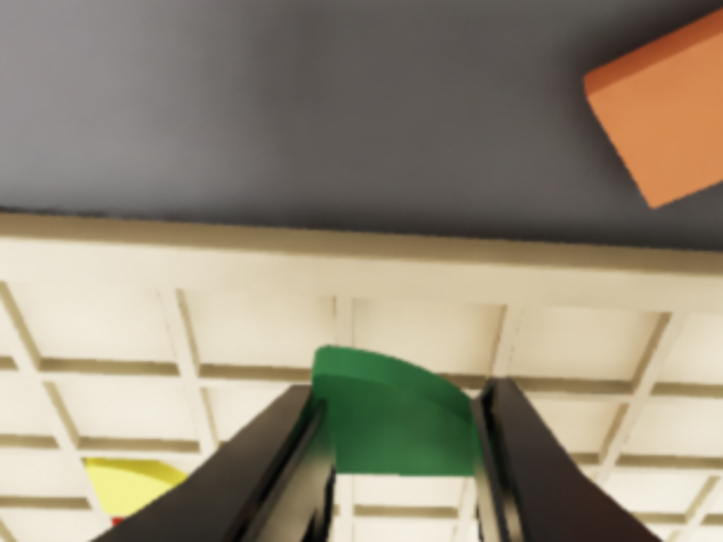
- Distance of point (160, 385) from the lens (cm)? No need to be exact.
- 18cm.
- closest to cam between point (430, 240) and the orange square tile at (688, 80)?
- The orange square tile at (688, 80).
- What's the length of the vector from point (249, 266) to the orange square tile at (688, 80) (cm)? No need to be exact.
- 7cm.
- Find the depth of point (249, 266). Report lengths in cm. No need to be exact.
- 15cm.
